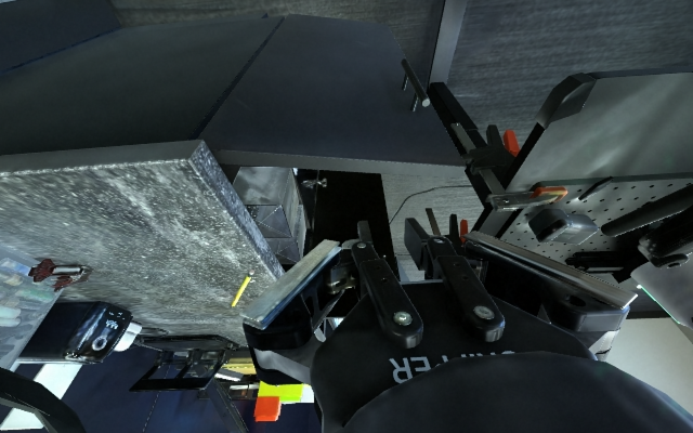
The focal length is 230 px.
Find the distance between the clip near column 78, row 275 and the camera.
13.5 in.
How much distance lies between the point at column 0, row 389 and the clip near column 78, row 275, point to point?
17.4 in.
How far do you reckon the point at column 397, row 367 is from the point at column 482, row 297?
1.5 in.
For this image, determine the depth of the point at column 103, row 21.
28.7 in.
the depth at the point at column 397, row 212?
61.2 in.
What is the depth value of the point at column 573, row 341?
2.7 in.
